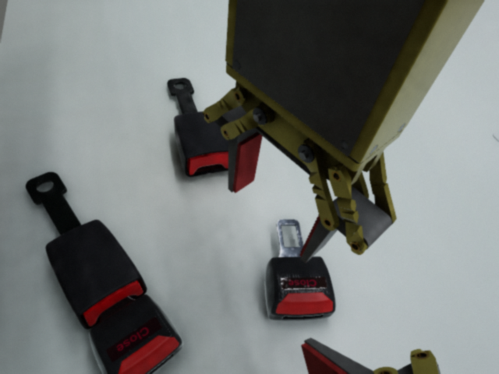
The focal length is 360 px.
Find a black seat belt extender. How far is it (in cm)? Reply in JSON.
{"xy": [309, 286], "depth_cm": 27.4}
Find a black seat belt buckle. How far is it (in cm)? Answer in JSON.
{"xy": [108, 281], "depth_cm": 25.5}
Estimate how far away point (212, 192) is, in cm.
35.5
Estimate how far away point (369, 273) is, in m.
0.32
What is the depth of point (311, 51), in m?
0.15
